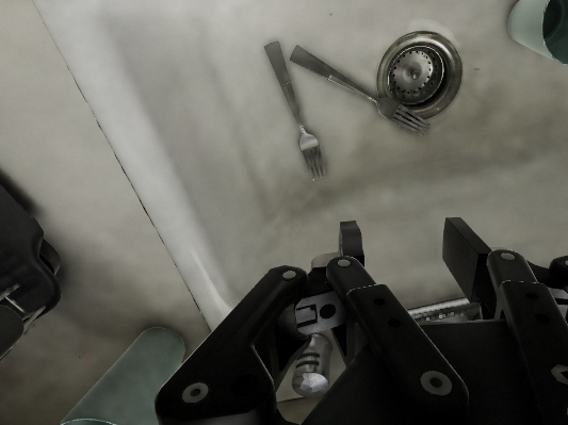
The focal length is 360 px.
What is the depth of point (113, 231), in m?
0.379
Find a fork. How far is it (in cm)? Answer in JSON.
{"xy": [284, 77], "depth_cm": 47.6}
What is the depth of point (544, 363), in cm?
7.3
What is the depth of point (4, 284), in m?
0.385
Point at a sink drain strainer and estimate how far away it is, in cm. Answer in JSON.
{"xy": [415, 76], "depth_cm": 50.0}
